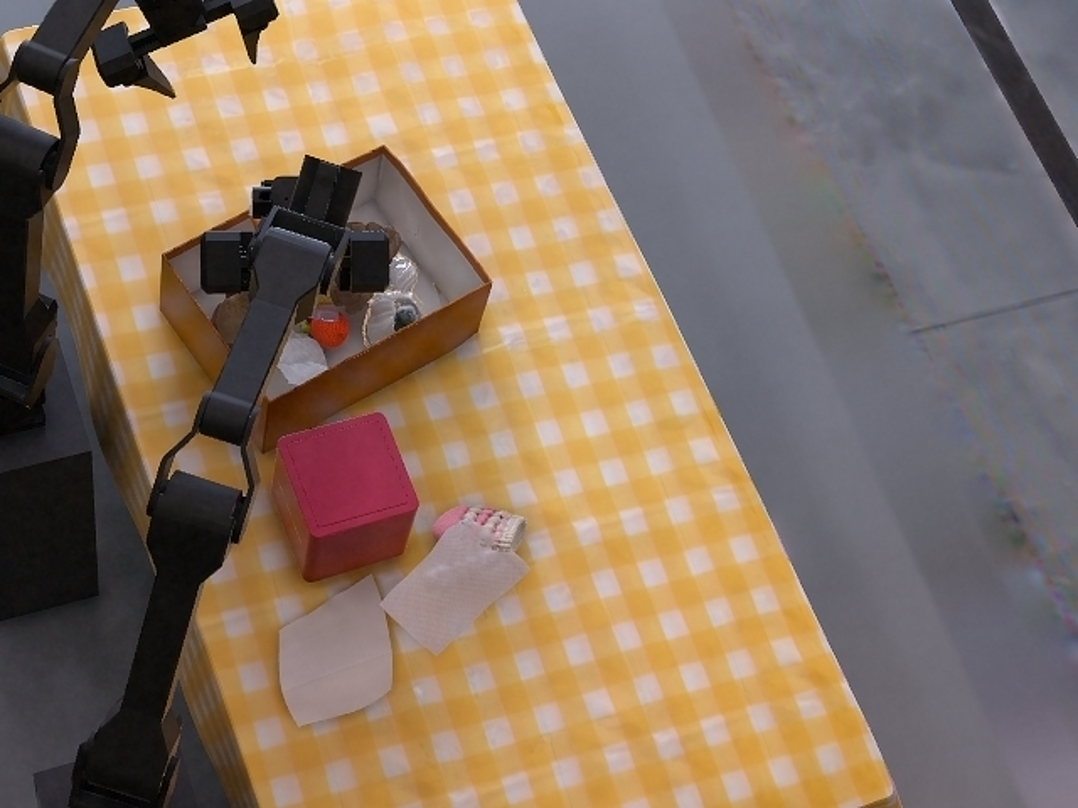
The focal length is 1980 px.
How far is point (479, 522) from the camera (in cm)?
205.1
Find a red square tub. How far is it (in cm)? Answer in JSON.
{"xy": [388, 544], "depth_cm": 202.7}
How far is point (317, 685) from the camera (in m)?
1.977
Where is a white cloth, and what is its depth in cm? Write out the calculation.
Location: (341, 669)
Endpoints: (279, 670), (388, 634)
Size in pixels = √((388 - 279)² + (670 - 634)²) = 115 px
Real size ≈ 11.7 cm
Depth = focal length × real size / size in pixels = 1980 × 11.7 / 115 = 201.4 cm
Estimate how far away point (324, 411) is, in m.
2.105
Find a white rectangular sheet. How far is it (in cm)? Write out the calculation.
Location: (437, 621)
Endpoints: (409, 634), (491, 546)
Size in pixels = √((491 - 409)² + (634 - 546)²) = 120 px
Real size ≈ 12.3 cm
Depth = focal length × real size / size in pixels = 1980 × 12.3 / 120 = 202.9 cm
